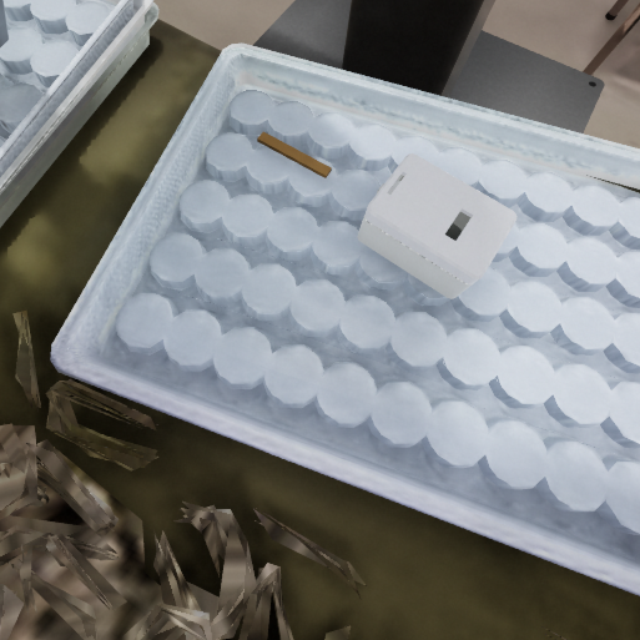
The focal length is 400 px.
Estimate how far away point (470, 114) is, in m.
0.10
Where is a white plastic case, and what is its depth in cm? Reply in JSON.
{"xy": [428, 200], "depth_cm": 8.3}
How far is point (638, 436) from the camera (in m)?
0.08
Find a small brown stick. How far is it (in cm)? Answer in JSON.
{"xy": [321, 170], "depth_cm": 10.0}
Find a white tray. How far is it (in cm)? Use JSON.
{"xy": [595, 431], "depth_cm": 8.4}
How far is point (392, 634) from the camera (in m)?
0.07
